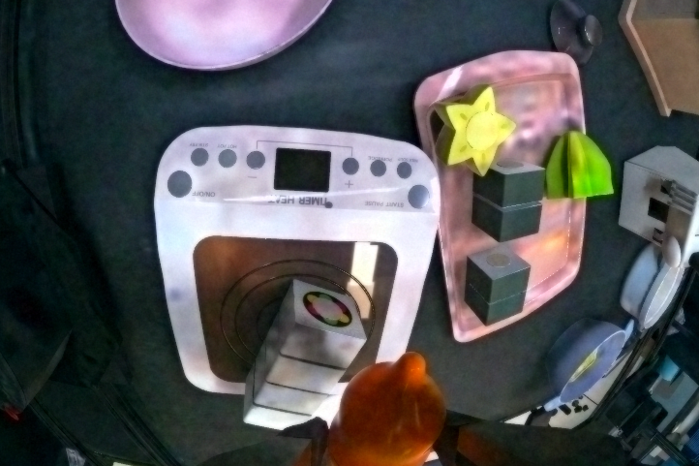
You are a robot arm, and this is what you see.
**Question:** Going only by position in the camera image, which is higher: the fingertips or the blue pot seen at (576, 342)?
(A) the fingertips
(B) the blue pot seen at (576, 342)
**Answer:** (B) the blue pot seen at (576, 342)

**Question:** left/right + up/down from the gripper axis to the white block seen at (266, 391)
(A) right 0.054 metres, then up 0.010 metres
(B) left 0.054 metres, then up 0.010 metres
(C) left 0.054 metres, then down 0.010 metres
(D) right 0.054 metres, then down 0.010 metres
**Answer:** (C) left 0.054 metres, then down 0.010 metres

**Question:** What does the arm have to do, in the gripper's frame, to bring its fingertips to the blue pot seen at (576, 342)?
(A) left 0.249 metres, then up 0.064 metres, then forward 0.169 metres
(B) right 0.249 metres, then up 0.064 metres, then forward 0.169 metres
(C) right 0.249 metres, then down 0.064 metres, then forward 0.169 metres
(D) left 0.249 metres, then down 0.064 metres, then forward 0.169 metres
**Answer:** (C) right 0.249 metres, then down 0.064 metres, then forward 0.169 metres

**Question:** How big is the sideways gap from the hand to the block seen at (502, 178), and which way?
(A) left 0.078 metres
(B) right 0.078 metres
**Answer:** (B) right 0.078 metres

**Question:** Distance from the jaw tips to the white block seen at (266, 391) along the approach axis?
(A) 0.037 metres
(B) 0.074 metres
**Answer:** (A) 0.037 metres

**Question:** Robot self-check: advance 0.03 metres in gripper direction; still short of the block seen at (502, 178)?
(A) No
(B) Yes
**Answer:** (B) Yes

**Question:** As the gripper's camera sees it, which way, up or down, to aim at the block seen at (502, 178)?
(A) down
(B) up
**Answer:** (B) up

